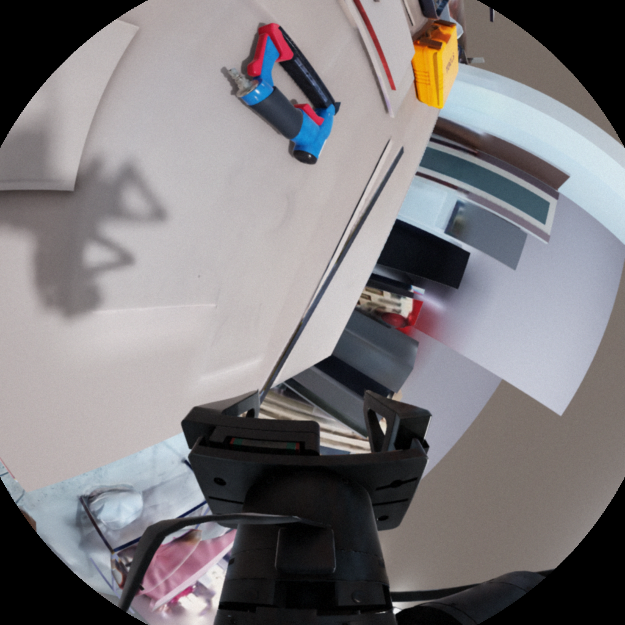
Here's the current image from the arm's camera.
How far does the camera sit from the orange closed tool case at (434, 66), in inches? Roughly 15.1 inches.
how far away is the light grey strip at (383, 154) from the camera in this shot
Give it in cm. It's 58.4 centimetres away.
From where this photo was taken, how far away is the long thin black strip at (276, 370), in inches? Estimated at 26.9 inches.
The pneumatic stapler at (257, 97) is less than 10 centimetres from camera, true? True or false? false
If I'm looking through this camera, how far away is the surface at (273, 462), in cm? It's 7.9 centimetres away.
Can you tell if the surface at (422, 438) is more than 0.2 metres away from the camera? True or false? false
